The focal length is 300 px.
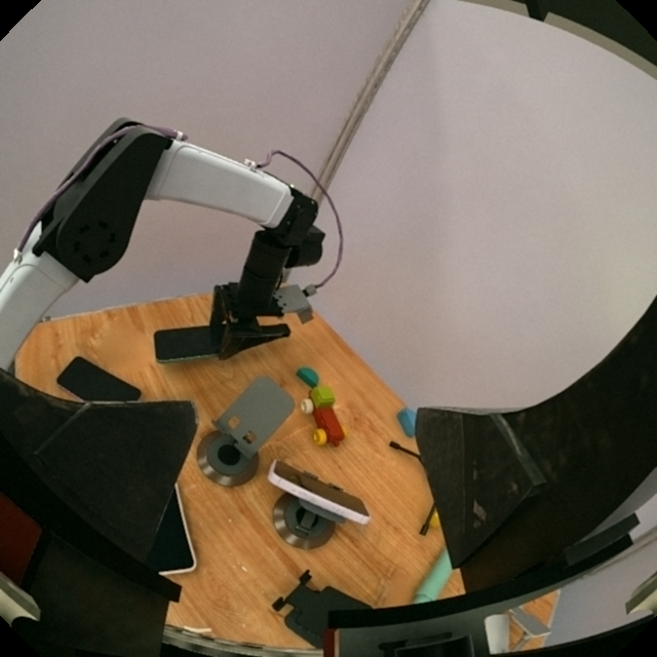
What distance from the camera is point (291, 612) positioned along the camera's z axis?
0.830 feet

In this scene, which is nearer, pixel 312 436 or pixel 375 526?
pixel 375 526

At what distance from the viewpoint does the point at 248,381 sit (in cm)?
53.1

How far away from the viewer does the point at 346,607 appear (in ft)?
0.757

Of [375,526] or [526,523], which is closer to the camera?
[526,523]

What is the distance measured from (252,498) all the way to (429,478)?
362 millimetres

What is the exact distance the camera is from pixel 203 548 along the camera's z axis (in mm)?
284

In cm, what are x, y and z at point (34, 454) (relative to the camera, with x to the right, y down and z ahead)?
(-6.1, 2.6, 3.7)

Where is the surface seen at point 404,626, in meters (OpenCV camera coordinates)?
(0.010, 0.041, 0.026)

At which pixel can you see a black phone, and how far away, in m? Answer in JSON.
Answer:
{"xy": [205, 340], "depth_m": 0.476}

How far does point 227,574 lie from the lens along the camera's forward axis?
270mm

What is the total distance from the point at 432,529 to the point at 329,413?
0.956ft

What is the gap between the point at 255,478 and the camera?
395 millimetres

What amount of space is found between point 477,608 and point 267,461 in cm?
44.7

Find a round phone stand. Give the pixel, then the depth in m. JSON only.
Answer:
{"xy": [240, 458], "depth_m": 0.400}

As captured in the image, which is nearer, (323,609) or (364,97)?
(323,609)

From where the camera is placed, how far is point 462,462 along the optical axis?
69 mm

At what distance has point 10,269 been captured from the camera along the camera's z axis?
0.488 ft

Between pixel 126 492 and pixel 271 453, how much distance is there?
1.330 ft
